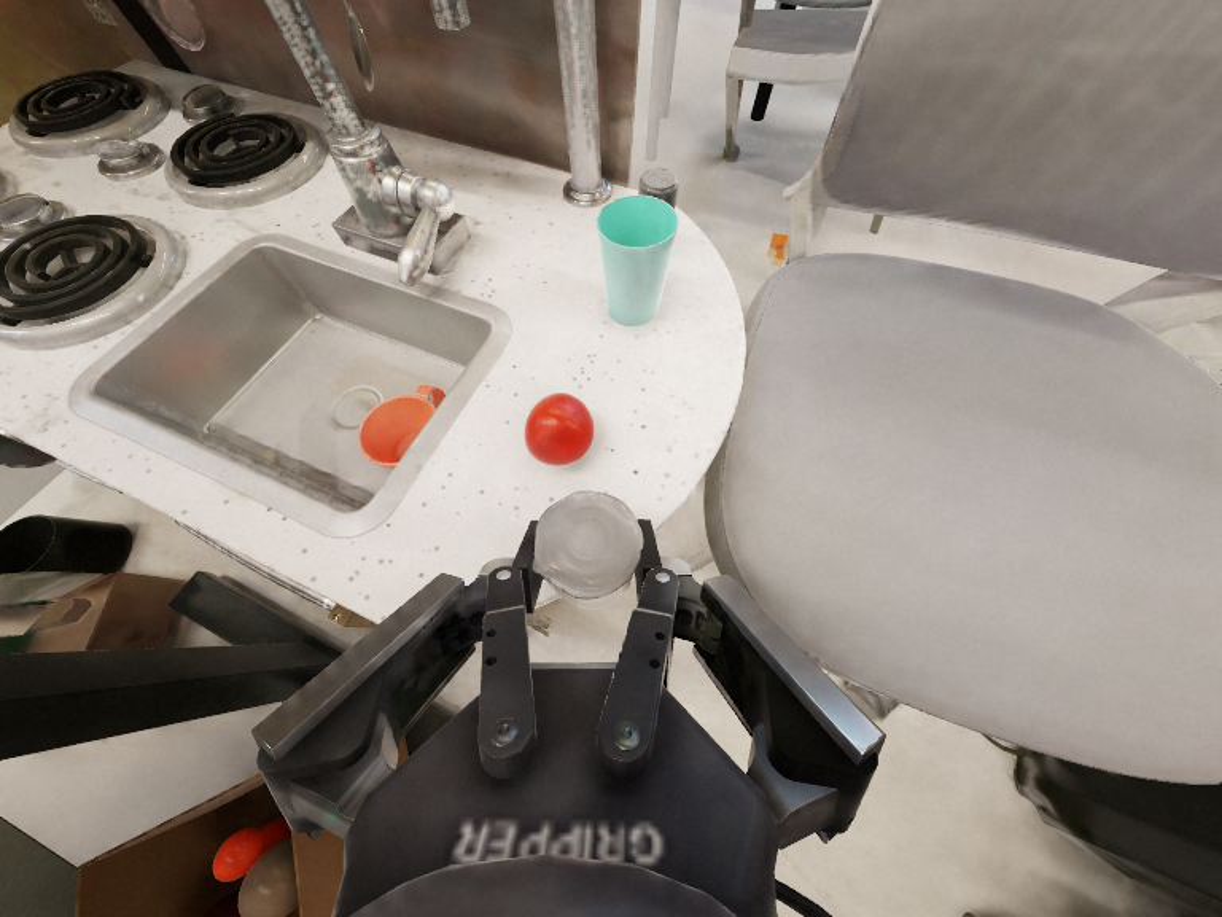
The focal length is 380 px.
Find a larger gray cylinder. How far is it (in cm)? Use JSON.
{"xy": [607, 534], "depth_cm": 15.1}
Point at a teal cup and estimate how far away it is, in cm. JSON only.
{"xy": [642, 255], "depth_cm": 21.8}
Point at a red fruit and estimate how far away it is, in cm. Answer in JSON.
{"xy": [554, 441], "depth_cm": 20.2}
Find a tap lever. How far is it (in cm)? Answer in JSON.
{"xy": [416, 260], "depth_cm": 26.2}
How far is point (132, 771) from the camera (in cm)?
62.0
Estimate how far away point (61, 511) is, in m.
0.800
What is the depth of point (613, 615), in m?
0.716
